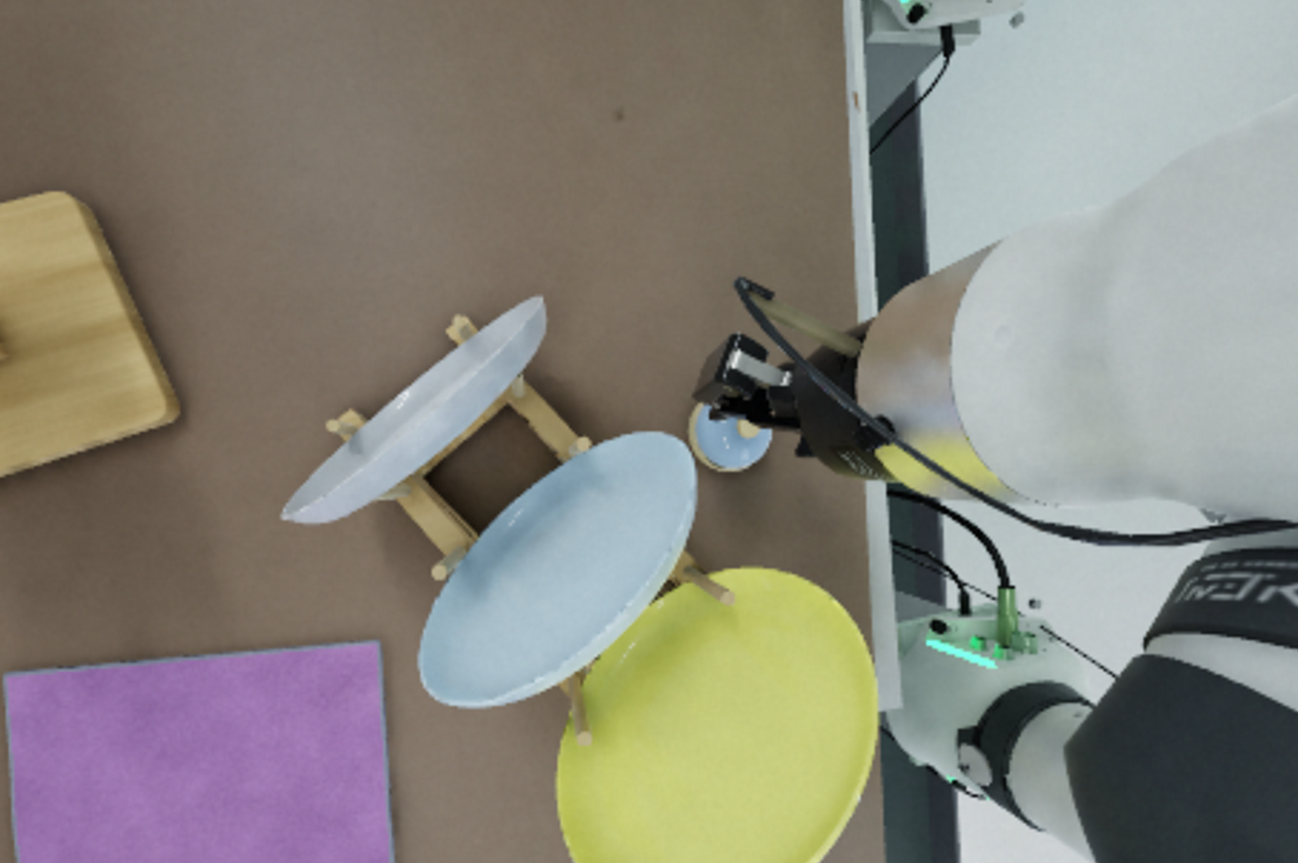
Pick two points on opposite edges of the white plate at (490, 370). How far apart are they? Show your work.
Physical size ≈ 15.3 cm
Edges: (299, 522), (545, 317)
Apparent size = √((545 - 299)² + (522 - 317)²) = 320 px
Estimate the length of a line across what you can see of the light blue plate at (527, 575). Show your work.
Physical size ≈ 18.0 cm
Edges: (436, 699), (687, 448)
Apparent size = √((687 - 436)² + (699 - 448)²) = 355 px
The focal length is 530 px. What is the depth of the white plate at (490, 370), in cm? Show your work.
Depth = focal length × physical size / apparent size = 530 × 15.3 / 320 = 25.3 cm
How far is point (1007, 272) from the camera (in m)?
0.143
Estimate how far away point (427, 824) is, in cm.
40.8
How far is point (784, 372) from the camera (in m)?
0.271
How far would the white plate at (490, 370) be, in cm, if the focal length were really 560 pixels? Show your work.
Depth = focal length × physical size / apparent size = 560 × 15.3 / 320 = 26.8 cm
